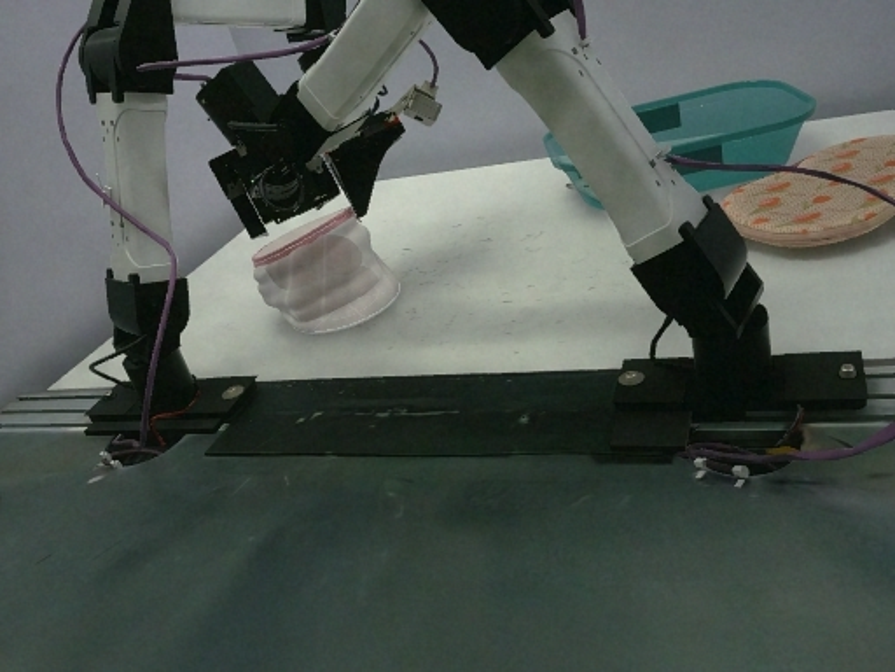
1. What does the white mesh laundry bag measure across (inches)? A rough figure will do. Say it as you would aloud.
Six inches
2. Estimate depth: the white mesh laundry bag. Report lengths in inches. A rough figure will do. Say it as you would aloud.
Forty inches
